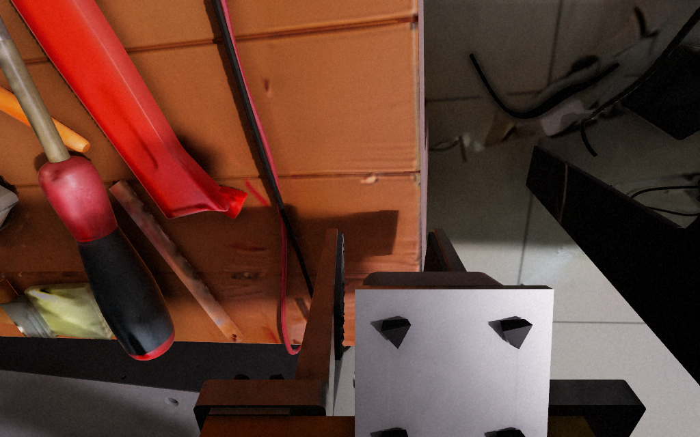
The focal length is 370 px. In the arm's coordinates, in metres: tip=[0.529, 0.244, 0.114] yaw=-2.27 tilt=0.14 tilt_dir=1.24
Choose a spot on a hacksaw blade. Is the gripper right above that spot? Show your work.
Hacksaw blade: at (173, 255)
Where the gripper would land: (386, 224)
Offset right in the picture ~ -0.114 m
Offset up in the picture ~ -0.031 m
Picture right, in the arm's axes = (cos(yaw), sin(yaw)) = (cos(-2.27), sin(-2.27)) = (-0.644, -0.765)
Picture up, in the arm's axes = (-sin(yaw), cos(yaw)) = (0.765, -0.644)
Move = offset right * picture right + offset up * picture up = -0.114 * (-0.644, -0.765) + (-0.031) * (0.765, -0.644) = (0.050, 0.107) m
Target = tip + move = (0.529, 0.244) + (0.050, 0.107) = (0.579, 0.351) m
Distance to move = sqrt(0.050**2 + 0.107**2) = 0.118 m
Lined up (within 0.02 m)? 0.118 >= 0.02, so no
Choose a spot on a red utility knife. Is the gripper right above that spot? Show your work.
Red utility knife: at (150, 142)
Where the gripper would land: (386, 224)
Offset right in the picture ~ -0.100 m
Offset up in the picture ~ 0.038 m
Picture right, in the arm's axes = (cos(yaw), sin(yaw)) = (cos(-2.27), sin(-2.27)) = (-0.644, -0.765)
Picture up, in the arm's axes = (-sin(yaw), cos(yaw)) = (0.765, -0.644)
Move = offset right * picture right + offset up * picture up = -0.100 * (-0.644, -0.765) + 0.038 * (0.765, -0.644) = (0.093, 0.052) m
Target = tip + move = (0.529, 0.244) + (0.093, 0.052) = (0.622, 0.296) m
Distance to move = sqrt(0.093**2 + 0.052**2) = 0.107 m
Lined up (within 0.02 m)? 0.107 >= 0.02, so no
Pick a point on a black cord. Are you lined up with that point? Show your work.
Black cord: at (541, 107)
Where the gripper would land: (386, 224)
Offset right in the picture ~ 0.179 m
Offset up in the picture ~ -0.032 m (as if seen from straight overhead; perspective puts the point's pixel above the landing spot)
Picture right, in the arm's axes = (cos(yaw), sin(yaw)) = (cos(-2.27), sin(-2.27)) = (-0.644, -0.765)
Picture up, in the arm's axes = (-sin(yaw), cos(yaw)) = (0.765, -0.644)
Move = offset right * picture right + offset up * picture up = 0.179 * (-0.644, -0.765) + (-0.032) * (0.765, -0.644) = (-0.140, -0.116) m
Target = tip + move = (0.529, 0.244) + (-0.140, -0.116) = (0.389, 0.128) m
Distance to move = sqrt((-0.140)**2 + (-0.116)**2) = 0.182 m
Lined up (within 0.02 m)? 0.182 >= 0.02, so no
